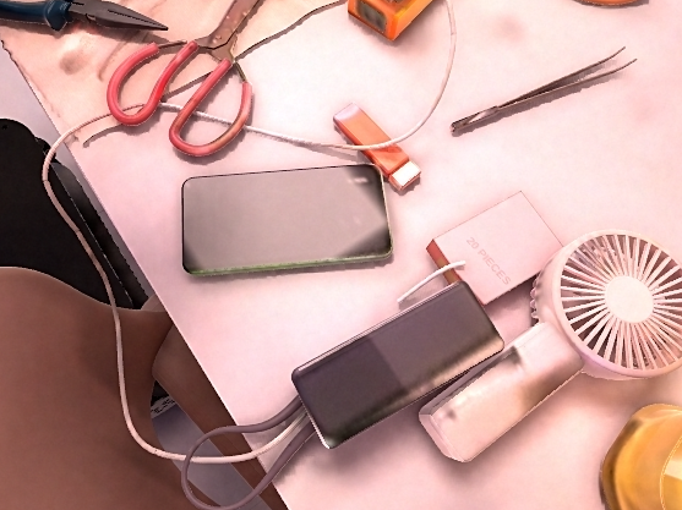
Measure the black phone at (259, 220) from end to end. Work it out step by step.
Actual size ≈ 15.9 cm
Endpoints: (182, 227), (387, 211)
Apparent size = sqrt((387 - 182)^2 + (227 - 211)^2) = 206 px
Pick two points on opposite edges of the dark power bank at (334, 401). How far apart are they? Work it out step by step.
Actual size ≈ 5.1 cm
Endpoints: (310, 360), (355, 436)
Apparent size = sqrt((355 - 310)^2 + (436 - 360)^2) = 88 px
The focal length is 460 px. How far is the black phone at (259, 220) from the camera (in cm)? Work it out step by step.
Depth = focal length * actual size / apparent size = 460 * 15.9 / 206 = 35.5 cm
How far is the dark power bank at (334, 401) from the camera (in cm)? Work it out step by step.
Depth = focal length * actual size / apparent size = 460 * 5.1 / 88 = 26.7 cm
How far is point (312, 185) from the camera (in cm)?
37.0
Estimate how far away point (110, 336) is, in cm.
52.8
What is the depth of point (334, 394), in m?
0.279
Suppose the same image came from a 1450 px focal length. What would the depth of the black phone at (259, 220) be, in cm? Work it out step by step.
Depth = focal length * actual size / apparent size = 1450 * 15.9 / 206 = 111.9 cm
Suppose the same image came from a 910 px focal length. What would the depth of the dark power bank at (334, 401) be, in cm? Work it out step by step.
Depth = focal length * actual size / apparent size = 910 * 5.1 / 88 = 52.7 cm
